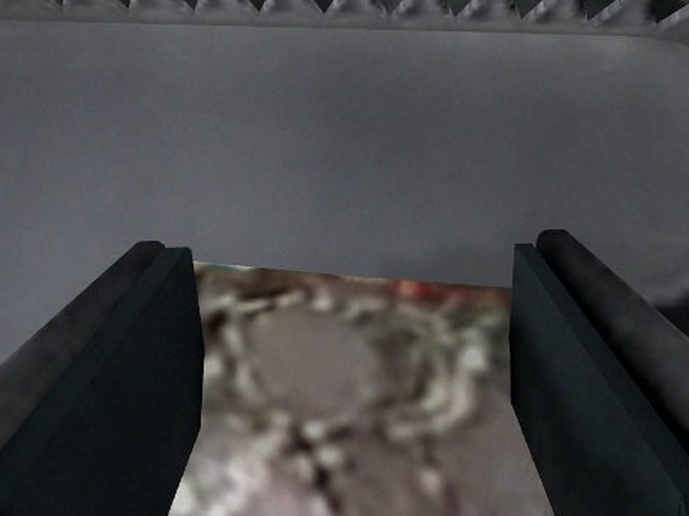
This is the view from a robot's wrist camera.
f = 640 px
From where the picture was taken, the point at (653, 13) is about 11 centimetres away.
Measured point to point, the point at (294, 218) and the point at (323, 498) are 5 centimetres apart.
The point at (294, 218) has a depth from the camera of 11 centimetres.
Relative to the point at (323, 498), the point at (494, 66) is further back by 4 centimetres.
